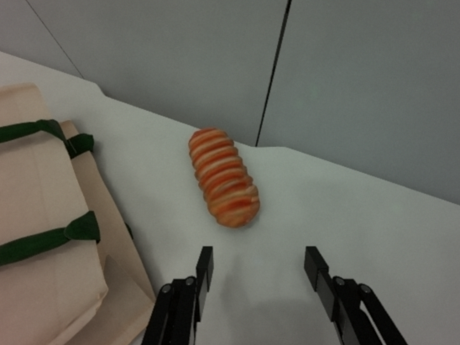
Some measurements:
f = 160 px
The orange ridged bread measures six centimetres across.
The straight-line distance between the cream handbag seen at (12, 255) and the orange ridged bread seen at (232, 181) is sixteen centimetres.
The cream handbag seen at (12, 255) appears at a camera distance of ten centimetres.
